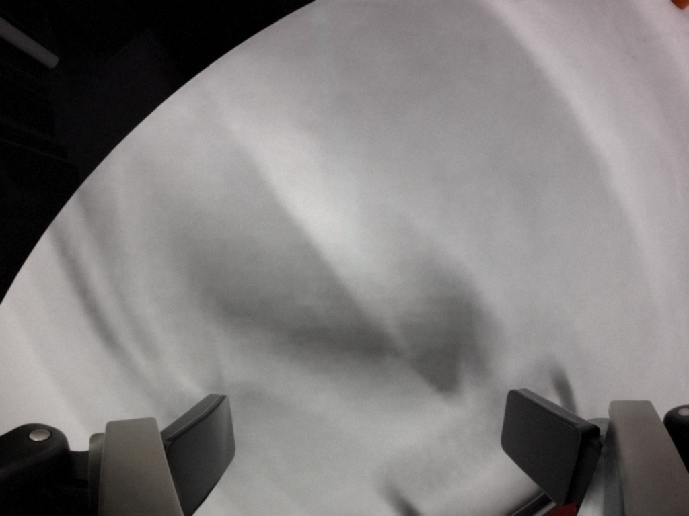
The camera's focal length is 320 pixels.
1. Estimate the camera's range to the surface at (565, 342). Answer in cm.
11.9
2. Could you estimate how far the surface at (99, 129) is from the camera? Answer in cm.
78.8
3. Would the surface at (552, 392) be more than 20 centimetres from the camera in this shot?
no
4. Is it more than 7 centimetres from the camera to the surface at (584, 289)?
yes
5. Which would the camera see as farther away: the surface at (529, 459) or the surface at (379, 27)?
surface at (379, 27)
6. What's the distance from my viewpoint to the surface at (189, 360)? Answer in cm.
10.9
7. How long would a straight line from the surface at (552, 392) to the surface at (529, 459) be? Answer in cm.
7.0
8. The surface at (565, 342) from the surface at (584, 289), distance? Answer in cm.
2.5
